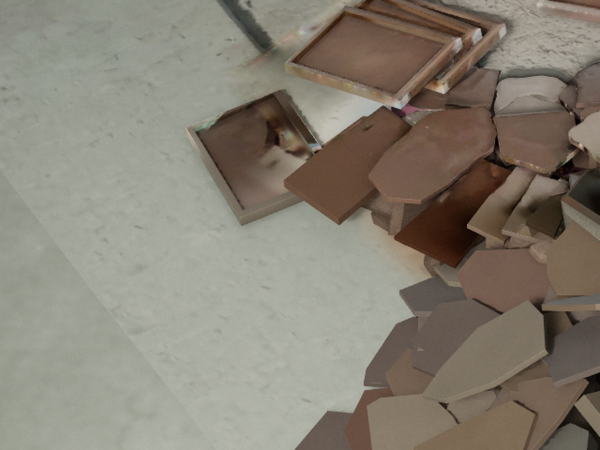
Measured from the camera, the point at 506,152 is 2.62 meters away.
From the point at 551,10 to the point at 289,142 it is 0.39 meters.
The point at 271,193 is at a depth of 2.70 meters.
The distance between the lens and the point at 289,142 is 2.76 meters.
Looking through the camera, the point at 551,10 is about 2.88 meters away.
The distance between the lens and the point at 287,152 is 2.75 meters.
